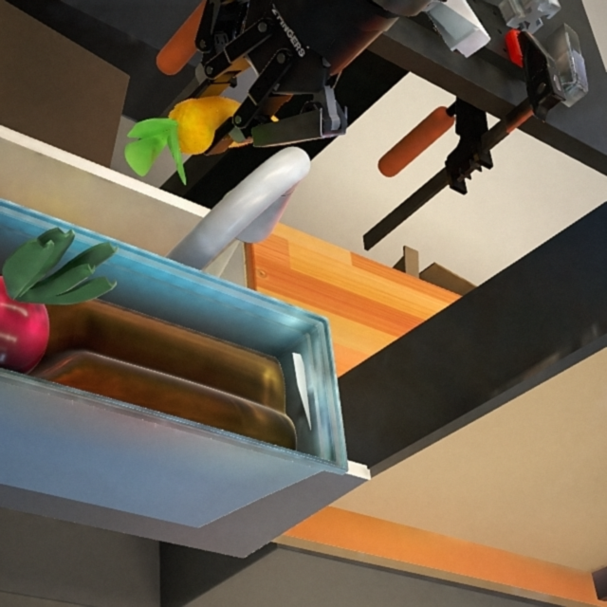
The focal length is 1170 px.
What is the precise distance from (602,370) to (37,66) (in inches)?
40.51

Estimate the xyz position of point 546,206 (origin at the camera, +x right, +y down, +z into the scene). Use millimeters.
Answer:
(532, -212, 2552)

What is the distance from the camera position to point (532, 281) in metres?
0.67

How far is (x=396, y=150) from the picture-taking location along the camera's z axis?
1169mm

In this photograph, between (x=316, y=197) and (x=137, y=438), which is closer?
(x=137, y=438)

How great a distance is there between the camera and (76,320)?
0.60 meters

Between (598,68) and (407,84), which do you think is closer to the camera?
(598,68)

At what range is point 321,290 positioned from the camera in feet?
3.15

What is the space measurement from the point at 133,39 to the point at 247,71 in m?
0.42

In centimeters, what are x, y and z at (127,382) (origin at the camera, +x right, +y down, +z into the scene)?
(-8.7, 3.9, 58.0)

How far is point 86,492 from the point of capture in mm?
640

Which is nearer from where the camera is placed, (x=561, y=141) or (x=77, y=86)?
(x=561, y=141)

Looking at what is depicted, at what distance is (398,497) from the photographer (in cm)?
83.3

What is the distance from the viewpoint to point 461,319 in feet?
2.31

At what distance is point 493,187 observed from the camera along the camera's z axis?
8.010ft

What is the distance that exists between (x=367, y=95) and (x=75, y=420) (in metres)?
0.66

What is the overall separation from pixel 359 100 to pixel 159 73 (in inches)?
25.96
